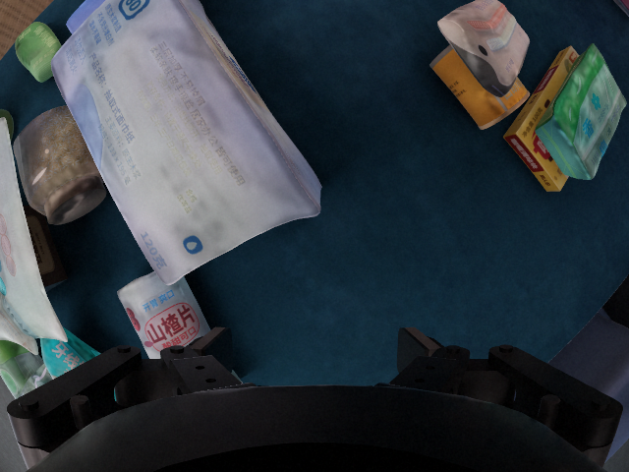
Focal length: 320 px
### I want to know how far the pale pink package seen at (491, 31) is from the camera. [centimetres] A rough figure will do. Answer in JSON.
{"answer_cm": 18}

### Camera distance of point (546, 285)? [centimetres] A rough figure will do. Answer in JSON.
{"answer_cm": 27}

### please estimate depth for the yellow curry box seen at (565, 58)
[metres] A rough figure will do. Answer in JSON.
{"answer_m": 0.22}

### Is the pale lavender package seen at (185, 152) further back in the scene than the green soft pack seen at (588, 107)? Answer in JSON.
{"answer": false}

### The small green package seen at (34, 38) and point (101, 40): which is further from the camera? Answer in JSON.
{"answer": "small green package seen at (34, 38)"}

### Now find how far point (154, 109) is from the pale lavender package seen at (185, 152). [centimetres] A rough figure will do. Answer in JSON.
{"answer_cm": 3}

